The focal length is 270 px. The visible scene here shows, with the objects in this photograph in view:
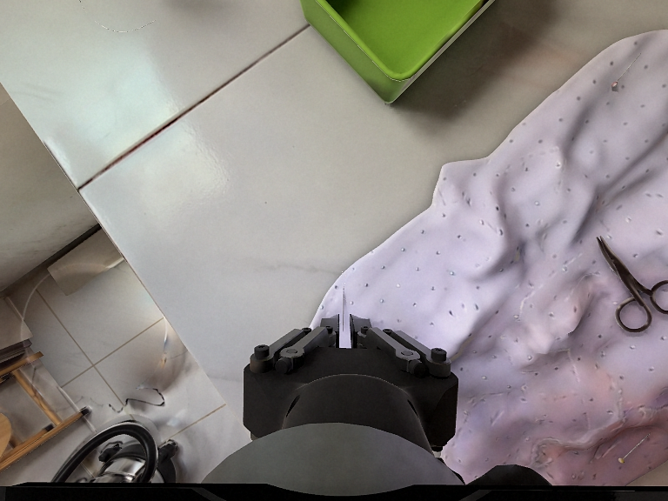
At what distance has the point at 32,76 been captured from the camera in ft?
0.811

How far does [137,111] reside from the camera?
0.812ft

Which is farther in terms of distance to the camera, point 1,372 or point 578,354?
point 1,372

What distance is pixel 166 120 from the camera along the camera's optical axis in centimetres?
24.8

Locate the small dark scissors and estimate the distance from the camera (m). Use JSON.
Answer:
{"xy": [616, 267], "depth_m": 0.211}

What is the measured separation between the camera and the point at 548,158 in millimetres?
225

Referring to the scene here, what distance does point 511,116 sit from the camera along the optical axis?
0.794 ft

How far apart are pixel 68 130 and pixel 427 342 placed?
0.374 metres

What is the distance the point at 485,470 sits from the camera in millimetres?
240

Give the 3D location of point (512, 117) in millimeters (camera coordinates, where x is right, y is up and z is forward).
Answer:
(158, 117, 242)

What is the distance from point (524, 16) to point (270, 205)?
0.900 feet

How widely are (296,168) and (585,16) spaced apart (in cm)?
28.1

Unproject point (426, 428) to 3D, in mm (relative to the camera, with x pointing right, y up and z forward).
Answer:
(34, -66, 101)

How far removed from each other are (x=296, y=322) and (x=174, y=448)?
132.4cm

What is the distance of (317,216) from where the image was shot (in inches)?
9.87

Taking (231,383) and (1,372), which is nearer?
(231,383)

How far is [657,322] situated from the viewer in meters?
0.223

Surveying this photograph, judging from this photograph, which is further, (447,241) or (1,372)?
(1,372)
